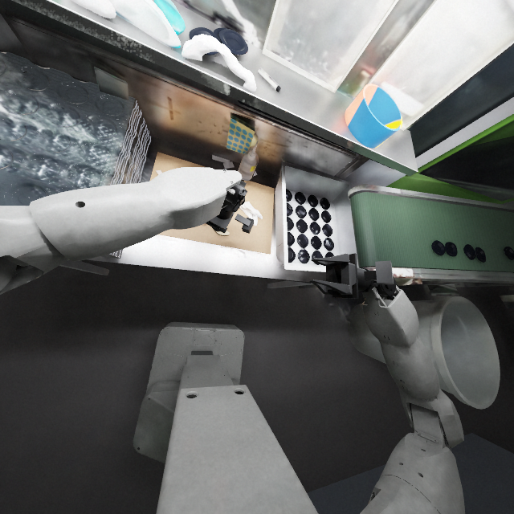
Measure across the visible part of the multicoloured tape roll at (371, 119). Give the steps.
Actual span ≈ 13.4 cm
Edge pixels: (354, 99), (391, 135)
Span in the image = √((391 − 354)² + (135 − 99)²) = 52 px
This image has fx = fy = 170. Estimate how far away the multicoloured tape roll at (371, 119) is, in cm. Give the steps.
Distance from the camera = focal length × actual span ÷ span in the image = 170 × 13.4 ÷ 52 = 43.8 cm
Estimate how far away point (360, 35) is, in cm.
37.2
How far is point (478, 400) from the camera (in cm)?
104.2
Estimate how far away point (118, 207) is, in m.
0.256
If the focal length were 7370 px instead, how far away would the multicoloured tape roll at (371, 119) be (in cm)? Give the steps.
Distance from the camera = focal length × actual span ÷ span in the image = 7370 × 13.4 ÷ 52 = 1899.2 cm
